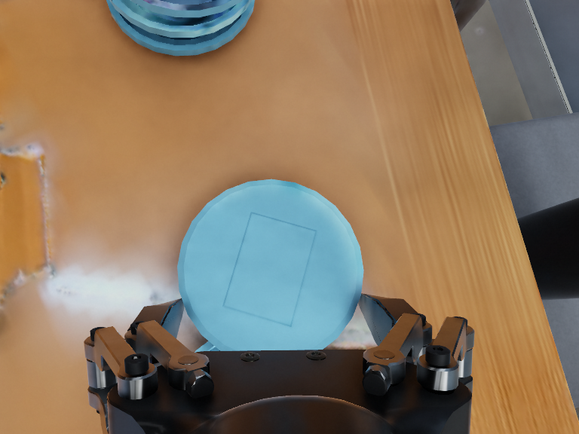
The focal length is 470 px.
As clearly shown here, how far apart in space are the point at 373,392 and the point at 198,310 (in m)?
0.12

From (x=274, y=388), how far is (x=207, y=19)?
0.680ft

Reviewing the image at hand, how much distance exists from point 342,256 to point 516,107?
1098 millimetres

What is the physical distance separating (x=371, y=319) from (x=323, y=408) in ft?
0.41

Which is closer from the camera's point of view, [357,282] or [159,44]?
[357,282]

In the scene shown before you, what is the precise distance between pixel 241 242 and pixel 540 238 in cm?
54.3

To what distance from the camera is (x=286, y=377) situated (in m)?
0.13

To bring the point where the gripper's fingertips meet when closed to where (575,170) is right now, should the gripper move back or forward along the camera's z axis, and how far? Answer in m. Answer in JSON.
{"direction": "forward", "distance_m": 0.605}

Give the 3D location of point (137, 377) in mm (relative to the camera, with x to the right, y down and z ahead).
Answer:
(-37, 40, 113)

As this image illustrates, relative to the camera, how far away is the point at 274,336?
216 millimetres

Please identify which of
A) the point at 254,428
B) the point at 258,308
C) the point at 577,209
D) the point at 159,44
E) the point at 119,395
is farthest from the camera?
the point at 577,209

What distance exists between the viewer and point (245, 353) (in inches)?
5.51

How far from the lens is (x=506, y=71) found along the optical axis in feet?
3.85

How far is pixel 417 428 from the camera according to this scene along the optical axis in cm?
10.8

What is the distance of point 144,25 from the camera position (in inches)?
9.62

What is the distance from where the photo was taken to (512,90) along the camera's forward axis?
1.17m

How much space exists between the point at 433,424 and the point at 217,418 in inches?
1.98

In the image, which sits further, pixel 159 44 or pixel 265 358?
pixel 159 44

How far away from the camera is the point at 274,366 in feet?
0.44

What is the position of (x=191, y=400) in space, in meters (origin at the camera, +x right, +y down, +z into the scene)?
(-0.024, 0.045, 0.113)

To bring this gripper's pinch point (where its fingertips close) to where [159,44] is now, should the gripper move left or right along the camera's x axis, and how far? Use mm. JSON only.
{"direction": "left", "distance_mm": 65}

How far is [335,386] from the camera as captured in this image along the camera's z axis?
0.12 m

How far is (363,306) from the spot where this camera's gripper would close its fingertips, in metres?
0.05

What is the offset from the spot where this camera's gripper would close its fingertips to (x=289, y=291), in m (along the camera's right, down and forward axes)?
(0.009, -0.006, -0.016)

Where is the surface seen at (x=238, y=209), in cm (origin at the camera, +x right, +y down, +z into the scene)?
(-2.5, -0.3, 22.7)

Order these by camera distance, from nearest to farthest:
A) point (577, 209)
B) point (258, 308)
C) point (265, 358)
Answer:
point (265, 358) → point (258, 308) → point (577, 209)

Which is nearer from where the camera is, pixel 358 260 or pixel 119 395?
pixel 119 395
